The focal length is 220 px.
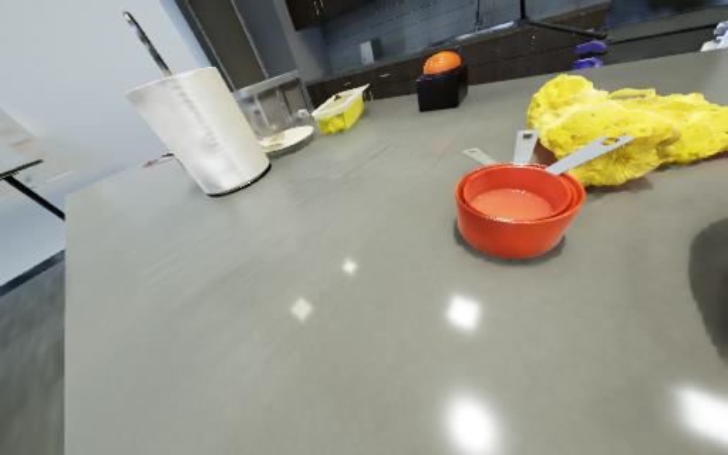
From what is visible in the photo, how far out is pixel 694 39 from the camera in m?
0.669

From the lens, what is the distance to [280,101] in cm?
83.4

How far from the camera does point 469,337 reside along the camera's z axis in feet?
0.508

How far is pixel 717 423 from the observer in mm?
102

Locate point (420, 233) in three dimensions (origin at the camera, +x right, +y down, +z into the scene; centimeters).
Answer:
(6.3, 0.7, 24.4)

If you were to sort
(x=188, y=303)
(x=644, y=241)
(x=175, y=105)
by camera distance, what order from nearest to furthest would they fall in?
1. (x=644, y=241)
2. (x=188, y=303)
3. (x=175, y=105)

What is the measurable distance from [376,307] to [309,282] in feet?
0.269

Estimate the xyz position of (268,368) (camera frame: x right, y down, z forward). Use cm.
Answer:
(-7.7, 11.4, 17.5)

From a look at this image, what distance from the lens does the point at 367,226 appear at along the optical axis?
27.8 cm

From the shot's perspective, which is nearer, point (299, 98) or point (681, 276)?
point (681, 276)

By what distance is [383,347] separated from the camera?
16.5 centimetres

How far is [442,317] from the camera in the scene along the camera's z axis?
0.557 feet

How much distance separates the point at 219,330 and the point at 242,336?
0.031m

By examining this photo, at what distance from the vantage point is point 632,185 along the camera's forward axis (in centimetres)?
21.9

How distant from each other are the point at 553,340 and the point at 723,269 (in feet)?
0.419

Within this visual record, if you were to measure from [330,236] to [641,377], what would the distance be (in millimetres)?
264

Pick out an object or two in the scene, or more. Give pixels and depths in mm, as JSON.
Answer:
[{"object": "red button", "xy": [442, 76], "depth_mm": 503}, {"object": "paper towel holder", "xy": [137, 31], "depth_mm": 361}, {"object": "white paper towel roll", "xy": [229, 145], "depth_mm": 446}, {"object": "measuring cup", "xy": [485, 189], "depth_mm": 231}, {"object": "red measuring cups", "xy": [505, 232], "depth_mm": 172}]

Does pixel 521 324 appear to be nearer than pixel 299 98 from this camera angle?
Yes
